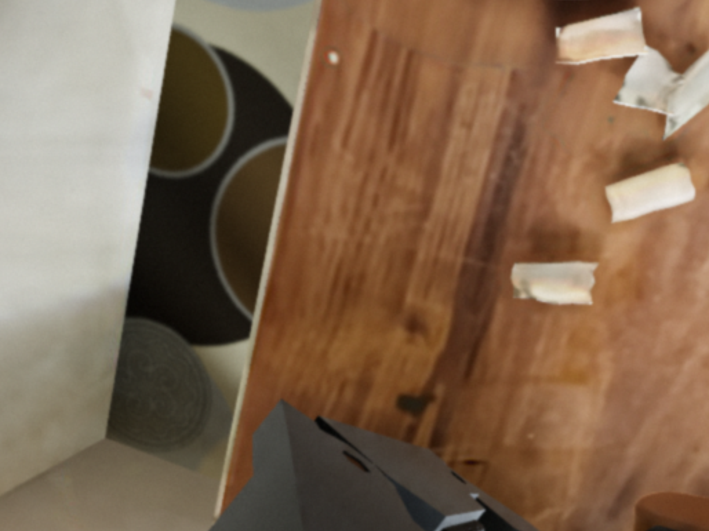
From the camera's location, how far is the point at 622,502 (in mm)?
182

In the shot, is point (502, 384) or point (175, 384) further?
point (175, 384)

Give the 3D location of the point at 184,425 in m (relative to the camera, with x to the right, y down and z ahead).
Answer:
(-0.184, 0.181, 0.793)

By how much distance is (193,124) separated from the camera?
731mm

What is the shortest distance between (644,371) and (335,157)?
0.335 ft

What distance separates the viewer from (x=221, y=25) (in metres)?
0.70

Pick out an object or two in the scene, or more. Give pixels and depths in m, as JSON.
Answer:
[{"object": "white scrap", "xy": [686, 101], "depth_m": 0.161}, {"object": "cream scrap", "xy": [570, 43], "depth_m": 0.170}]

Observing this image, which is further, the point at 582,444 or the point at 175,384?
the point at 175,384

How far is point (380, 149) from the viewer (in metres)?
0.19

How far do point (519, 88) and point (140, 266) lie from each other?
656mm

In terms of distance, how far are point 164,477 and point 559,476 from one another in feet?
2.18

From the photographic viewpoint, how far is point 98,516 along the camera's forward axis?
0.69 meters

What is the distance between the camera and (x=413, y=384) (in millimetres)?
199

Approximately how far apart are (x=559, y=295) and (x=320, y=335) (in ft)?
0.23

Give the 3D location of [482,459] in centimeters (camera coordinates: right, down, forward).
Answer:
(3.7, 5.7, 19.5)

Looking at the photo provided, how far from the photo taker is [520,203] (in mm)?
181

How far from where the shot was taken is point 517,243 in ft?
0.60
